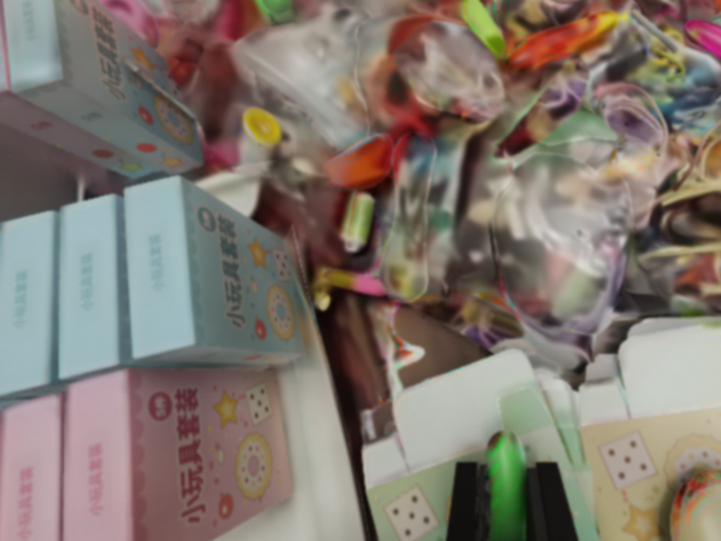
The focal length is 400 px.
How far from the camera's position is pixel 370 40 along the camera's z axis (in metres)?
0.236

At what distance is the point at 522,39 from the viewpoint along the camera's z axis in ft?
0.592

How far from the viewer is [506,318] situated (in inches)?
6.79

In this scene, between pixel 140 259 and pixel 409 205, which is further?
pixel 409 205

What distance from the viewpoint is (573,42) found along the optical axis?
16.6 cm

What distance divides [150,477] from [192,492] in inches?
0.79

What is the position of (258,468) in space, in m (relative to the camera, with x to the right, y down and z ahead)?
(-0.038, 0.092, 0.210)

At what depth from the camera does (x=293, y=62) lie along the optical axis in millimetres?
233

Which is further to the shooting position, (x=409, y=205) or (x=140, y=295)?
(x=409, y=205)

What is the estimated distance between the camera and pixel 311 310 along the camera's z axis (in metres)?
0.218

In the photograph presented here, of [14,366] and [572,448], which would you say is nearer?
[572,448]

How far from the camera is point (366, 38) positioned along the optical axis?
23.9 centimetres

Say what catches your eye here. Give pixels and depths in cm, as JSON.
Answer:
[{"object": "pink box", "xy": [24, 492], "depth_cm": 16.7}, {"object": "light blue box", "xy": [182, 262], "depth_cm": 16.8}]

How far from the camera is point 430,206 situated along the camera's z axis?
0.204 m

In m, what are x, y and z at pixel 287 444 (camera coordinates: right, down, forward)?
(-0.029, 0.093, 0.237)

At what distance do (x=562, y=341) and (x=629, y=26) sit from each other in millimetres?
154

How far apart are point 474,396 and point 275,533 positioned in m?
0.139

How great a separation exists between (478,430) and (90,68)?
233 millimetres
